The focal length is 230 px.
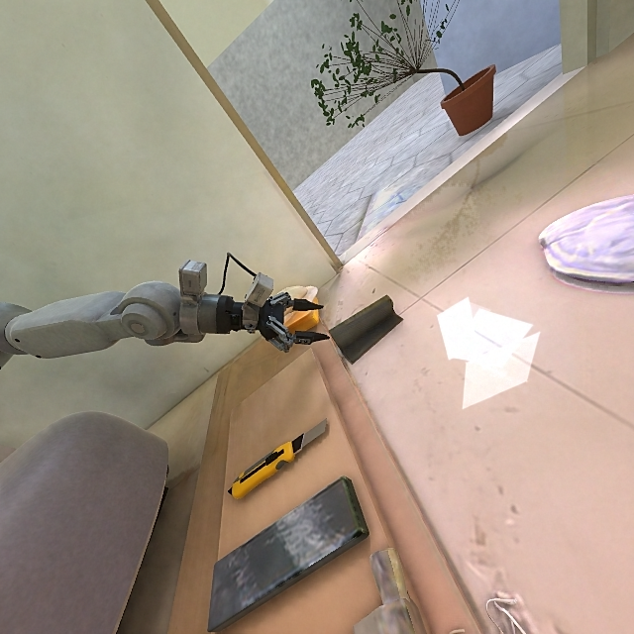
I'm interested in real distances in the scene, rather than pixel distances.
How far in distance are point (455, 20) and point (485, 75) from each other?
2.997ft

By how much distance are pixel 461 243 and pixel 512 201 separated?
5.39 inches

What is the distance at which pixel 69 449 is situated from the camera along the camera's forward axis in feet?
1.195

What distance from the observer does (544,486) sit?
22.1cm

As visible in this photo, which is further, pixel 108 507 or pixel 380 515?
pixel 108 507

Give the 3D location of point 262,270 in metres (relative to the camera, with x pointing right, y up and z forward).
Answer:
(-0.168, 0.141, 0.713)

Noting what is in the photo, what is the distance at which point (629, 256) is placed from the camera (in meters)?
0.282

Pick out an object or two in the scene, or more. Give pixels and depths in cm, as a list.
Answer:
- dark rectangular block (345, 520): 25.5 cm

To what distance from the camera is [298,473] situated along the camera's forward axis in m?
0.348

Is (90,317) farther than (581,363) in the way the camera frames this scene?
Yes

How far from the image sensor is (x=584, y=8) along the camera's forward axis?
64.2cm

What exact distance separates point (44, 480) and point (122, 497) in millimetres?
103

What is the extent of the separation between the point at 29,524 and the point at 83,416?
185mm

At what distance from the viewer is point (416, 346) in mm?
409

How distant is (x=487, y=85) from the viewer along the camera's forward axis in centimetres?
85.3

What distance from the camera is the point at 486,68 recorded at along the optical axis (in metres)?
0.881

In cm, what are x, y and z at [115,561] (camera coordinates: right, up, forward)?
(-28.2, -34.1, 32.6)

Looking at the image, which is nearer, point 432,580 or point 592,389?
point 432,580
